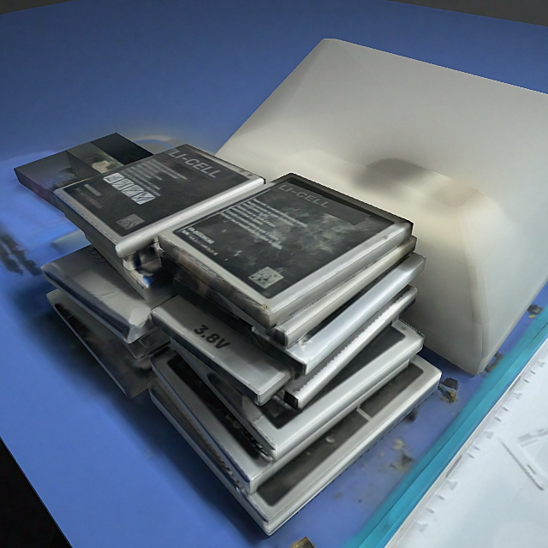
1. Relative to the camera, is the spot at (323, 153) nearer than the battery at (223, 354)? True or false?
false
2. I need to know which of the spot at (253, 237) and the spot at (503, 110) is farther from the camera.
the spot at (503, 110)
3. So how far away from us is the spot at (514, 291) in this picture (cm)?
17.8 centimetres
4. depth from camera for the spot at (332, 97)
Answer in cm.
26.8 centimetres
5. Find the distance between the spot at (360, 358) and the camera. Answer in cm.
15.2 centimetres
6. How far is the battery at (223, 354) from the spot at (503, 110) (cm)?
19.8 centimetres
